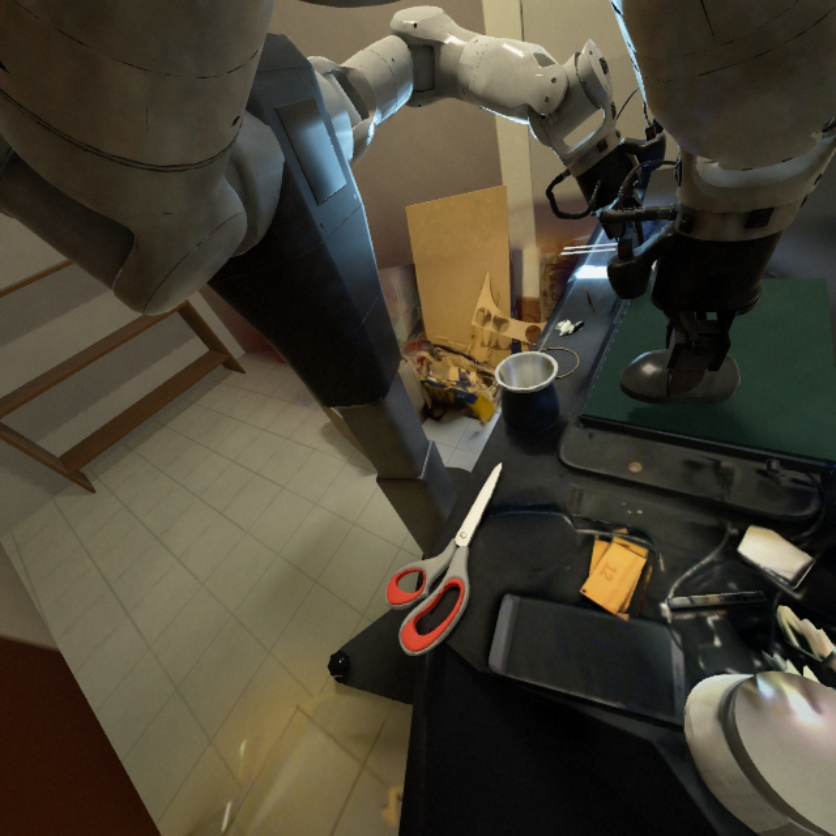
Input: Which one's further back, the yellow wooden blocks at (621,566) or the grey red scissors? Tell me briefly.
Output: Probably the grey red scissors.
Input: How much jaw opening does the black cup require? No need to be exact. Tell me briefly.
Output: Somewhere near 7 cm.
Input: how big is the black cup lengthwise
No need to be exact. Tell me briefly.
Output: Probably 12 cm.
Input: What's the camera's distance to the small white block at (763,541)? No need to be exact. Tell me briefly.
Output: I'd say 33 cm.
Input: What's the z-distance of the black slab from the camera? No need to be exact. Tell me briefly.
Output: 35 cm.
